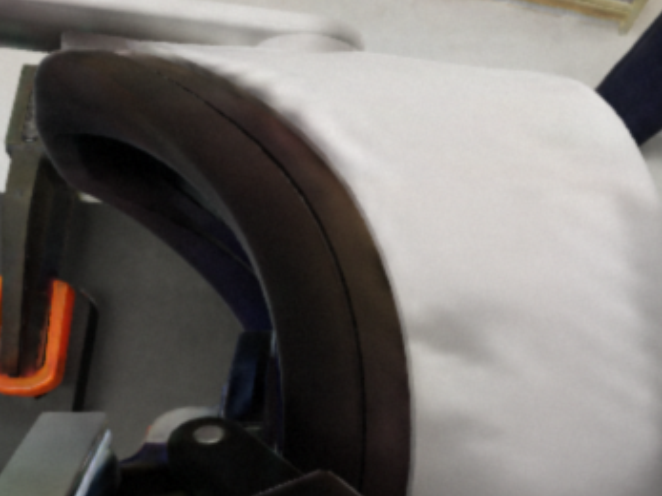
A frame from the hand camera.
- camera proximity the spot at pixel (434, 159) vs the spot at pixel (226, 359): the spot at pixel (434, 159)
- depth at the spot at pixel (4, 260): 252 mm
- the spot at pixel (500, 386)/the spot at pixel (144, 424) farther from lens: the spot at pixel (144, 424)
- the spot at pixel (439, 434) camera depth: 130 mm
